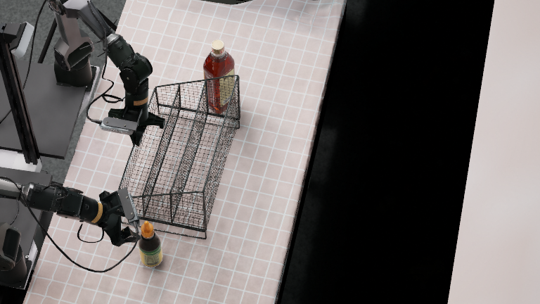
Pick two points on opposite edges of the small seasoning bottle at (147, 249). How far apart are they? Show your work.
Real span ≈ 5.6 cm
Edges: (139, 251), (161, 248)
Span in pixels = √((161 - 139)² + (251 - 248)²) = 22 px
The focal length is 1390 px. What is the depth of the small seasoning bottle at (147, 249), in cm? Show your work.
Distance = focal length × real span / span in pixels = 1390 × 5.6 / 22 = 353.8 cm
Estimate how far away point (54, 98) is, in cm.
371.5
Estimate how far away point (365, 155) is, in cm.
454.4
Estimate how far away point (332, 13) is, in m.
3.91
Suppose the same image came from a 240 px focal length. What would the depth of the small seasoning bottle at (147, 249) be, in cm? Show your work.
Distance = focal length × real span / span in pixels = 240 × 5.6 / 22 = 61.1 cm
